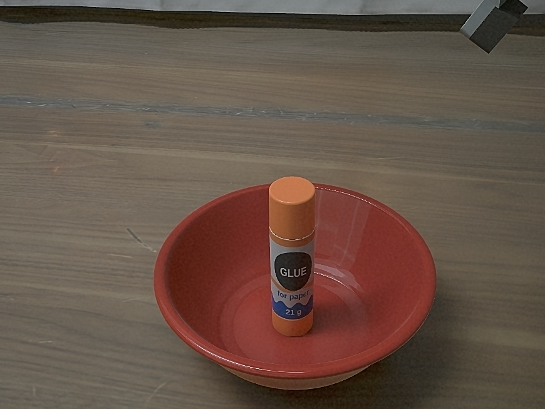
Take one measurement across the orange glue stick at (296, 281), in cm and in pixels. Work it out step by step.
Real size: about 2.5 cm
Edge pixels: (271, 281), (313, 281)
Size in the image = 313 - 271 = 42 px
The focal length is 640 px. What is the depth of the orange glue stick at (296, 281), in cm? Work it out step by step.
Distance = focal length * real size / size in the image = 640 * 2.5 / 42 = 38.1 cm
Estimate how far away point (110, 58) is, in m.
0.743
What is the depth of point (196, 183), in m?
0.532
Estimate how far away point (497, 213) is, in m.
0.486
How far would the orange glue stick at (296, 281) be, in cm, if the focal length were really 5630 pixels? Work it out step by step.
Distance = focal length * real size / size in the image = 5630 * 2.5 / 42 = 335.1 cm
